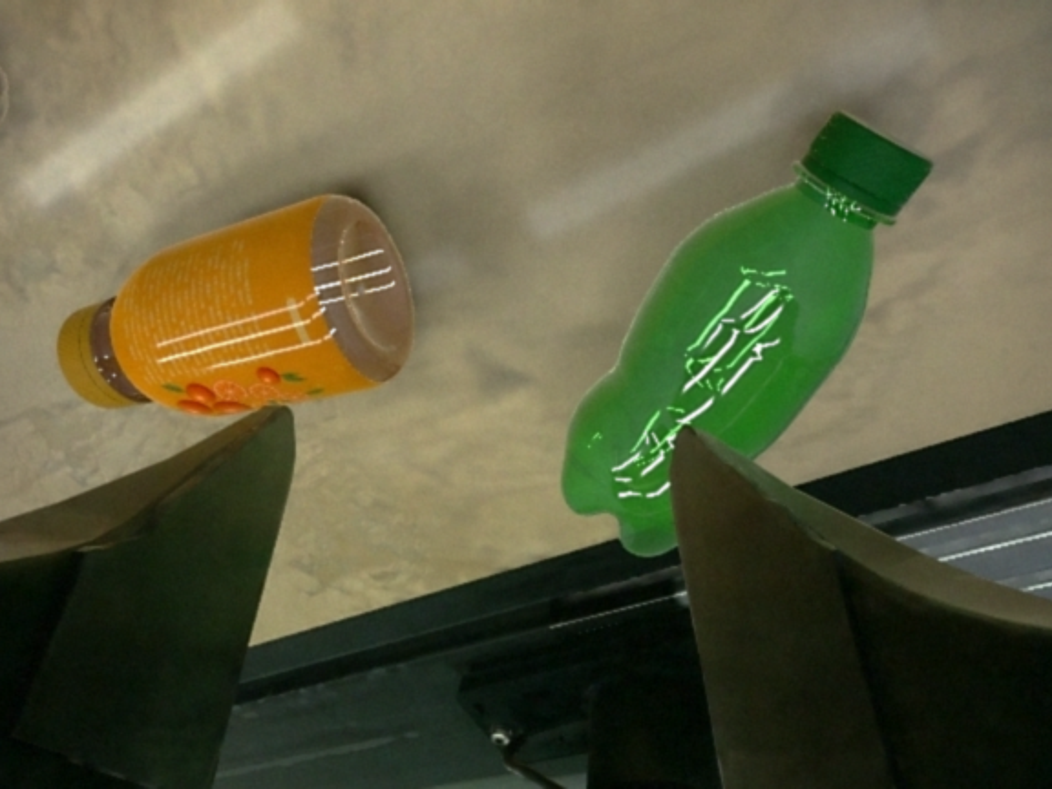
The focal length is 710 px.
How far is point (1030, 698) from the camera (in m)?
0.060
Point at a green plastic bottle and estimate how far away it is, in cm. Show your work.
Location: (782, 304)
Opposite edges: (616, 518), (843, 177)
Apparent size = √((843 - 616)² + (518 - 177)²) = 410 px
Actual size ≈ 11.9 cm
Distance = focal length · actual size / apparent size = 710 · 11.9 / 410 = 20.6 cm
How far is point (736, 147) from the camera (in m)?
0.225
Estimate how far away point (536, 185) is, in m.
0.240
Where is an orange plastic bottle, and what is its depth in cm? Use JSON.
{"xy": [201, 342], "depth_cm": 21.8}
